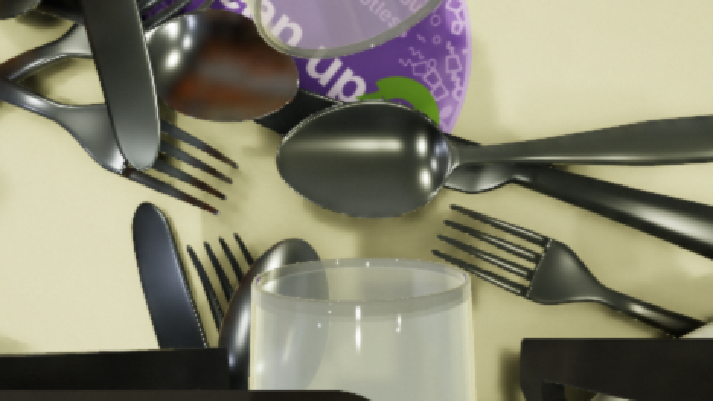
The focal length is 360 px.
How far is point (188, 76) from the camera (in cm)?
12.8
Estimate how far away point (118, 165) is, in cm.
13.3
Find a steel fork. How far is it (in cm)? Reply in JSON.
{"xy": [561, 272], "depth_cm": 13.6}
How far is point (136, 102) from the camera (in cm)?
12.4
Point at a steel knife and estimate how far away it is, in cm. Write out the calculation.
Location: (121, 70)
Opposite edges: (82, 19), (138, 4)
Span in pixels = sqrt((138 - 82)^2 + (19 - 4)^2) = 58 px
True span: about 1.9 cm
Depth = focal length * true span / span in pixels = 360 * 1.9 / 58 = 11.8 cm
